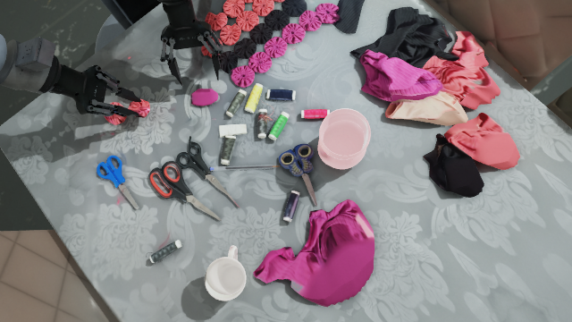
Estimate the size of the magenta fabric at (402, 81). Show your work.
Actual span ≈ 14.8 cm
Edges: (365, 71), (437, 92)
Apparent span = √((437 − 365)² + (92 − 71)²) = 75 px
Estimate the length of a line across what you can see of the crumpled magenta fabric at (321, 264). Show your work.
Actual span ≈ 18.5 cm
Edges: (295, 290), (367, 220)
Apparent span = √((367 − 295)² + (290 − 220)²) = 100 px
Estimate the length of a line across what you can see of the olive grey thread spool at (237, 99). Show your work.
Actual span ≈ 6.0 cm
Edges: (228, 115), (243, 90)
Apparent span = √((243 − 228)² + (115 − 90)²) = 29 px
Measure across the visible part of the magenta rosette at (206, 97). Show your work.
Actual span ≈ 5.8 cm
Edges: (190, 97), (217, 97)
Apparent span = 217 − 190 = 27 px
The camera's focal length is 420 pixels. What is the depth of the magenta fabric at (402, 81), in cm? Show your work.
Distance from the camera = focal length × actual span / apparent span = 420 × 14.8 / 75 = 82.9 cm
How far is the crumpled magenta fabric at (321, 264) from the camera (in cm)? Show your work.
Distance from the camera = focal length × actual span / apparent span = 420 × 18.5 / 100 = 77.7 cm
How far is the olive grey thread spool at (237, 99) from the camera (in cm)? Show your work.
Distance from the camera = focal length × actual span / apparent span = 420 × 6.0 / 29 = 86.9 cm
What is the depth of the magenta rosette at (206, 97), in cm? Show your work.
Distance from the camera = focal length × actual span / apparent span = 420 × 5.8 / 27 = 90.2 cm
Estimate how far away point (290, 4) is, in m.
0.92
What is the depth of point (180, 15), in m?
0.72
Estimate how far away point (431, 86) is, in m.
0.80
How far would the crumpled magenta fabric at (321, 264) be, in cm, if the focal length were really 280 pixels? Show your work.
Distance from the camera = focal length × actual span / apparent span = 280 × 18.5 / 100 = 51.8 cm
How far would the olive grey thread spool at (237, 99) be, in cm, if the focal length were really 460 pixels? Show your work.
Distance from the camera = focal length × actual span / apparent span = 460 × 6.0 / 29 = 95.2 cm
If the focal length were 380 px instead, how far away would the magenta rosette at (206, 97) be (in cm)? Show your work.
Distance from the camera = focal length × actual span / apparent span = 380 × 5.8 / 27 = 81.6 cm
